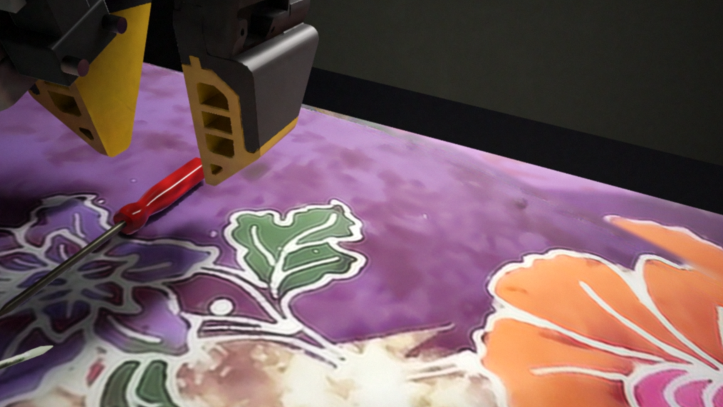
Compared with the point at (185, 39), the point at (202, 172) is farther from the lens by 8.5 centimetres.
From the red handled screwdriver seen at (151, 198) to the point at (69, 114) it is 4.4 centimetres.
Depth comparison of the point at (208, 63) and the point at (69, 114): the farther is the point at (69, 114).
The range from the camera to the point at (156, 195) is 25.2 centimetres.
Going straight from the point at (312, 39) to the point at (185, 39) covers 6.0 centimetres.
